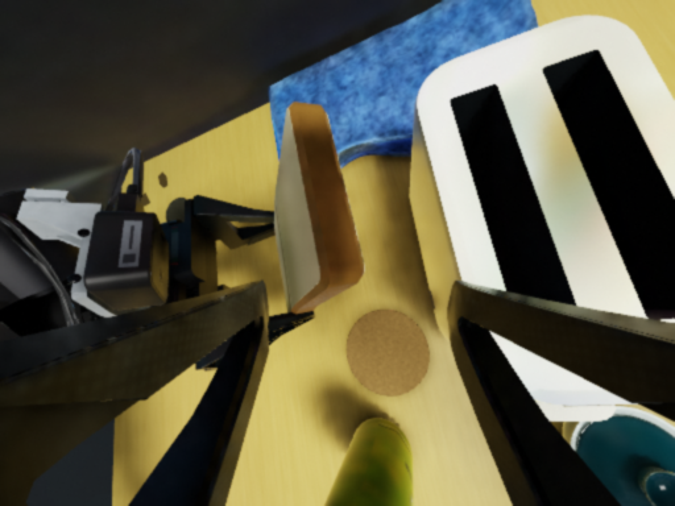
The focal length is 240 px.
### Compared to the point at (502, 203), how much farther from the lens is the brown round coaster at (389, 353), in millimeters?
117

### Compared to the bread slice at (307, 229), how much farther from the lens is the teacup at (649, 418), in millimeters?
81

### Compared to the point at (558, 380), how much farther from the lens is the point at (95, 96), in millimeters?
197

